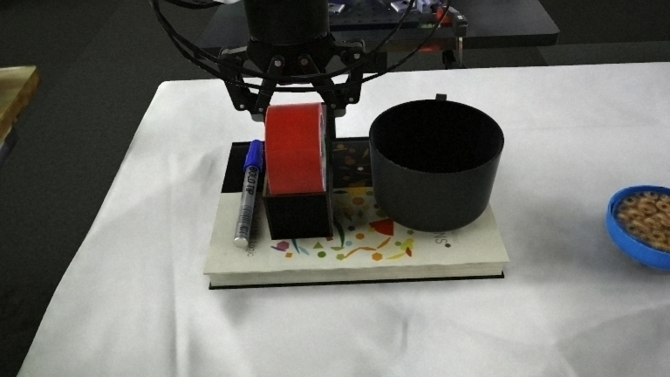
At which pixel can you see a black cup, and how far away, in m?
(433,143), 0.600 m

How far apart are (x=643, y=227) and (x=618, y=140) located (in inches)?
7.85

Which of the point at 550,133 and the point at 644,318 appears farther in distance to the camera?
the point at 550,133

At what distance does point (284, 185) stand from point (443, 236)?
0.162 m

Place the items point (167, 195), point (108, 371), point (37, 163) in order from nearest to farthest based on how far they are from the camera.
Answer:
point (108, 371) → point (167, 195) → point (37, 163)

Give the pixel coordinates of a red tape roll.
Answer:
[306, 144]

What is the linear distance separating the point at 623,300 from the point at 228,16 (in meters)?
0.790

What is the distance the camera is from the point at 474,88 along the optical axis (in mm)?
802

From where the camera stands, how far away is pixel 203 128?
0.751 meters

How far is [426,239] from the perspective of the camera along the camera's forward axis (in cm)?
53.3

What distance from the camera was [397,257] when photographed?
0.517m

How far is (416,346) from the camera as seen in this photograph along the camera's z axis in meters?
0.474

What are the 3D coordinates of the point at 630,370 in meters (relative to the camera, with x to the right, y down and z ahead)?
(0.238, 0.147, 0.448)

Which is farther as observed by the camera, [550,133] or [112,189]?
[550,133]

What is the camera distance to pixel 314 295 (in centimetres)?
52.1

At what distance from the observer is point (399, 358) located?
1.528 ft

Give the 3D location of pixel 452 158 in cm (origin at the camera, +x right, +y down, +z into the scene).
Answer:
(12.7, -3.3, 60.2)

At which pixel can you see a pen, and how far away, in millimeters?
(242, 224), 539 millimeters

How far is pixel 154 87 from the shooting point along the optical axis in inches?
91.89

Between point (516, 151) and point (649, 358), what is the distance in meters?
0.294
